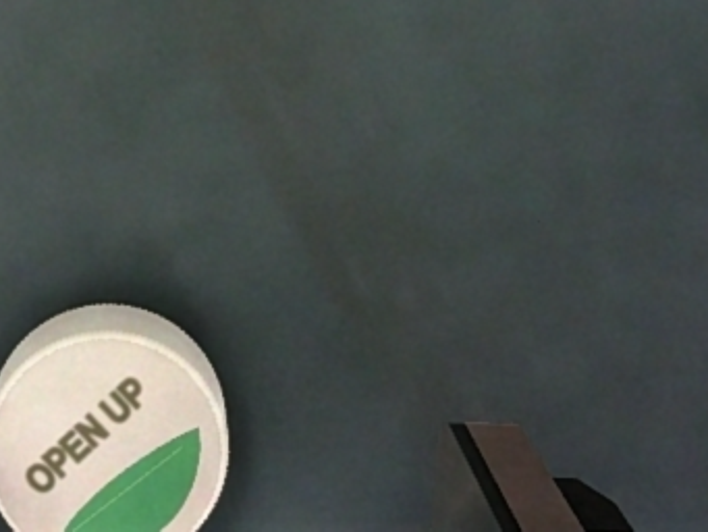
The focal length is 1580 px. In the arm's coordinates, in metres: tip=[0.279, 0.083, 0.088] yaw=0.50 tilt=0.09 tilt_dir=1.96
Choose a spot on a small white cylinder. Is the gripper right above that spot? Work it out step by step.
Small white cylinder: at (59, 406)
Going straight down, the gripper lands at: (129, 380)
Gap right in the picture ≈ -0.009 m
Gap up in the picture ≈ -0.003 m
Picture right, in the arm's axes = (cos(yaw), sin(yaw)) = (cos(0.50), sin(0.50)) = (0.878, 0.479)
Picture up, in the arm's axes = (-sin(yaw), cos(yaw)) = (-0.479, 0.878)
Move = gap right × picture right + gap up × picture up = -0.009 × (0.878, 0.479) + (-0.003) × (-0.479, 0.878) = (-0.006, -0.007) m
Goal = tip + move = (0.279, 0.083) + (-0.006, -0.007) = (0.273, 0.076) m
Length of the move = √((-0.006)² + (-0.007)²) = 0.009 m
Lined up (within 0.02 m)? 0.009 < 0.02, so yes
